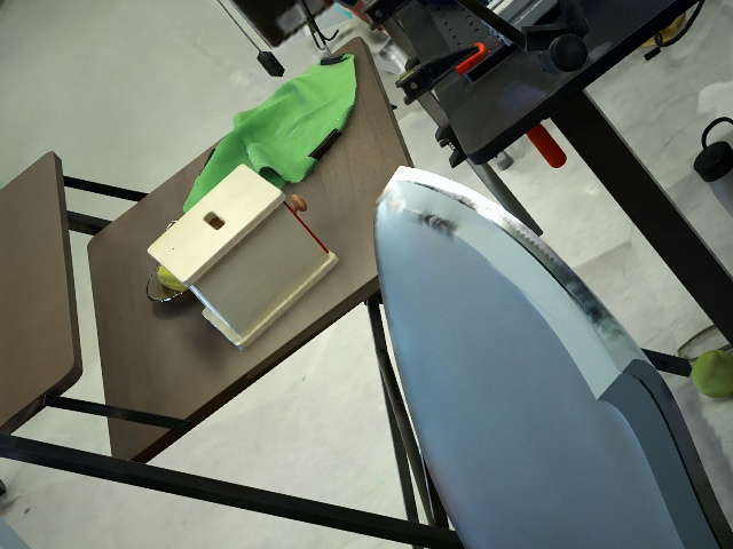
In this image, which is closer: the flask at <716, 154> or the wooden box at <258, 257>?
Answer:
Depth-wise, of the flask at <716, 154> and the wooden box at <258, 257>, the nearer is the wooden box.
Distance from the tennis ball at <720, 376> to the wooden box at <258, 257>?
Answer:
As the crow flies, the wooden box at <258, 257> to the tennis ball at <720, 376> is 89 cm.
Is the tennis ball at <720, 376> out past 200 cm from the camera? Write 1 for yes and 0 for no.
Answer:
1
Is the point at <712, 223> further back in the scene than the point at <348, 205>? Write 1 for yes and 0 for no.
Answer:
1
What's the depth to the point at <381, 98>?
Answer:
The depth of the point at <381, 98> is 356 cm.
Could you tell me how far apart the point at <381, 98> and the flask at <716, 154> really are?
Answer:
Straight-line distance, the point at <381, 98> to the flask at <716, 154>: 58 cm.
